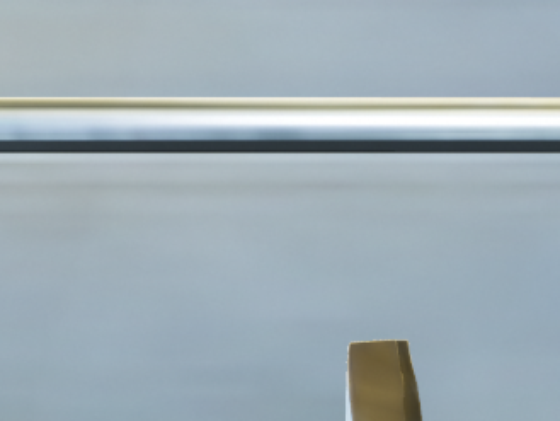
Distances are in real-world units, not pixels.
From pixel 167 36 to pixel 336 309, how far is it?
0.166m

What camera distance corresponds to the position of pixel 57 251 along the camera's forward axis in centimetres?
25.3

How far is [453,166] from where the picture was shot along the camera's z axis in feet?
0.889

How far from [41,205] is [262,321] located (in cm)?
5.2

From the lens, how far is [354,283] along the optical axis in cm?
24.6

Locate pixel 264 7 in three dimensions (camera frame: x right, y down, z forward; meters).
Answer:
(-0.004, -0.058, 0.400)

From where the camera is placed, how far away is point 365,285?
24.5 centimetres

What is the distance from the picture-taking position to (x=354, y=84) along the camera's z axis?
37.1 cm

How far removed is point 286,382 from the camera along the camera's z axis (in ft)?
0.748

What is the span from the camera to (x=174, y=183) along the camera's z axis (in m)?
0.267

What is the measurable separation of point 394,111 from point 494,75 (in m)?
0.082

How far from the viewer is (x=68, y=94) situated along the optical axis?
1.207ft

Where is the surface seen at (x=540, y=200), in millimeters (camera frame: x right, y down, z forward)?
(49, -2, 263)

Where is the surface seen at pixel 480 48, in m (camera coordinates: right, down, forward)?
(0.055, -0.044, 0.384)

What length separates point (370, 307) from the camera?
24.1 cm
